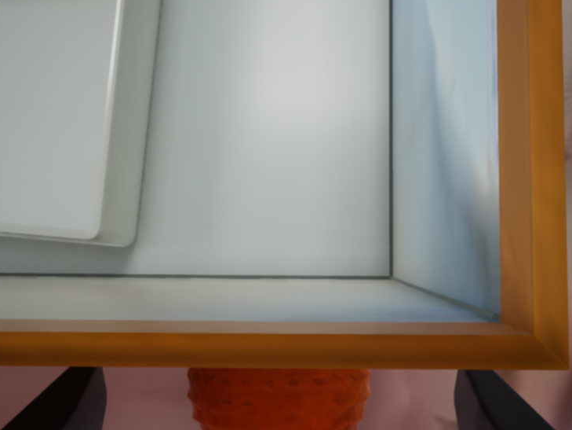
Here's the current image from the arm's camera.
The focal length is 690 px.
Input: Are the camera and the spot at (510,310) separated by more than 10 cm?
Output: No.
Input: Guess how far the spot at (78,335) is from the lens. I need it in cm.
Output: 6.1 cm.
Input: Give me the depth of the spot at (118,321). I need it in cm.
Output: 7.1 cm.
